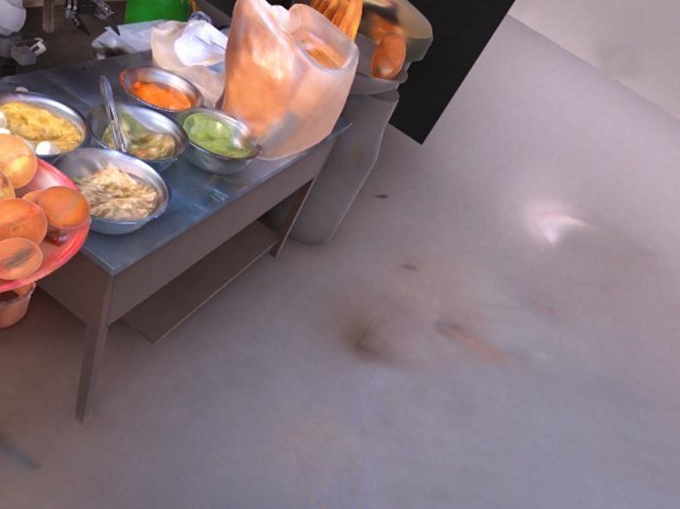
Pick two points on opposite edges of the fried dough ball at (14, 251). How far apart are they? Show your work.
Real size ≈ 6.2 cm
Edges: (14, 237), (14, 279)
Apparent size = 279 - 237 = 42 px
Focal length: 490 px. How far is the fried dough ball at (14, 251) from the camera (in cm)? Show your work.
Distance = focal length · real size / apparent size = 490 · 6.2 / 42 = 72.3 cm
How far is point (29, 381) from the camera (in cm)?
145.3
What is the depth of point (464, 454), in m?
1.918
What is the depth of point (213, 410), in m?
1.623
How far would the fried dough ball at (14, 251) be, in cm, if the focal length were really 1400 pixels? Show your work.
Distance = focal length · real size / apparent size = 1400 · 6.2 / 42 = 206.7 cm
